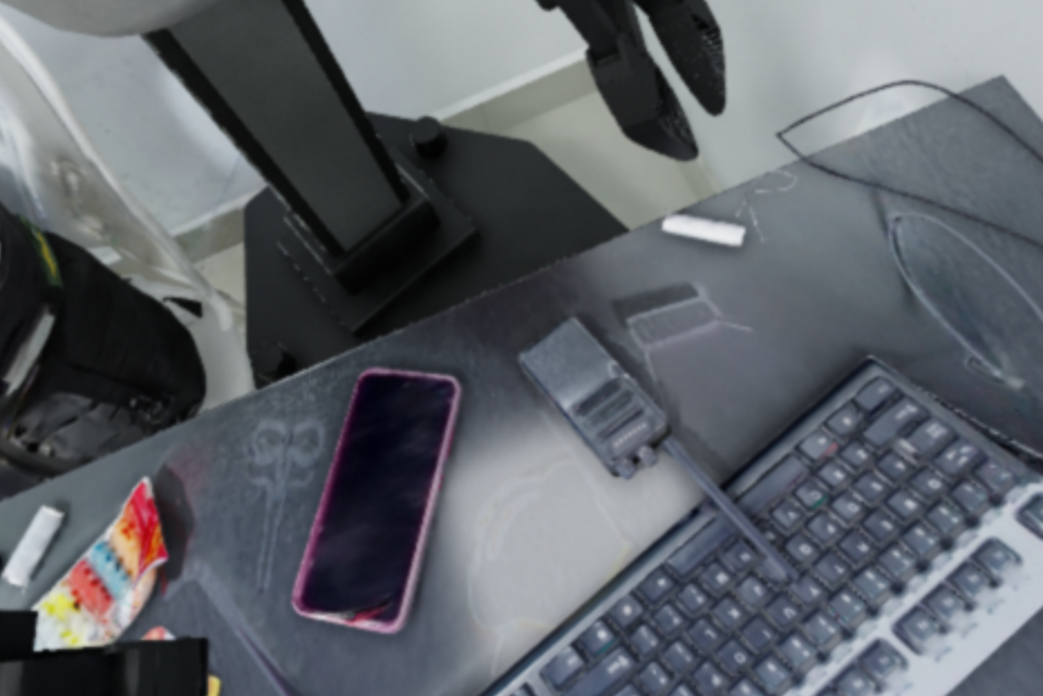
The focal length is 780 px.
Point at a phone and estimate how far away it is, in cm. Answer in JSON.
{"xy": [397, 439], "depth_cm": 56.4}
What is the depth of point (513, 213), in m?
1.210
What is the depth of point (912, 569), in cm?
44.9
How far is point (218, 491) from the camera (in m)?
0.591
